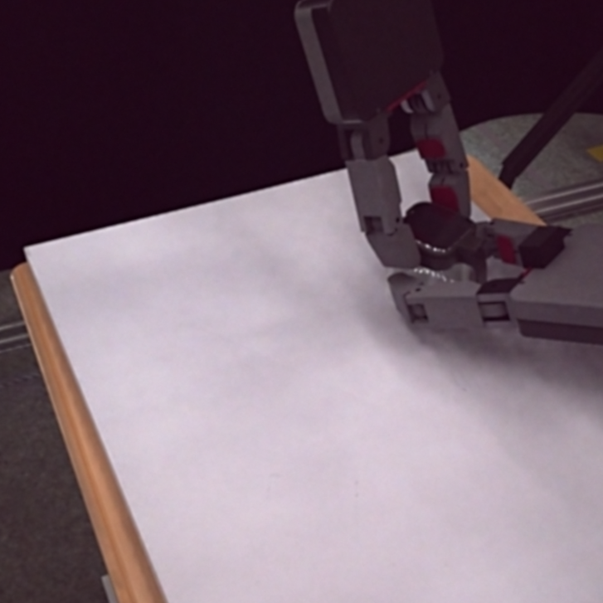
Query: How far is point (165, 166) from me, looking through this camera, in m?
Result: 2.17 m
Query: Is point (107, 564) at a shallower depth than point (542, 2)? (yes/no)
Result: Yes
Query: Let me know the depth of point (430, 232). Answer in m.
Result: 0.98 m
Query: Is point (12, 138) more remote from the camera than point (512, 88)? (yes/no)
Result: No
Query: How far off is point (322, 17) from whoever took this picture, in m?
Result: 0.84 m
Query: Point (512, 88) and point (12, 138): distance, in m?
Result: 1.26 m
